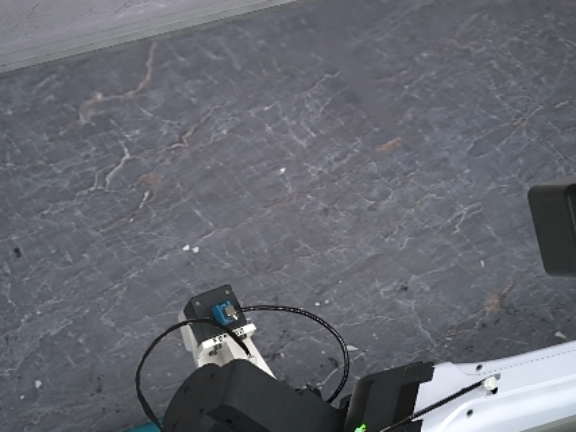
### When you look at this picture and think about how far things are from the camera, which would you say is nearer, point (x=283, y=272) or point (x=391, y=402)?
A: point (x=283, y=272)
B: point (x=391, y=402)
B

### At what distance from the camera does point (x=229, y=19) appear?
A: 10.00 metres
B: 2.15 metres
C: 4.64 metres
B

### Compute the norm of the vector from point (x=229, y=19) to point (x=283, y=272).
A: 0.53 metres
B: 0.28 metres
B

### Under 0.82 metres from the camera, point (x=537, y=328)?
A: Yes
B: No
B

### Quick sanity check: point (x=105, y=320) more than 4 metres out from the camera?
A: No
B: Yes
A

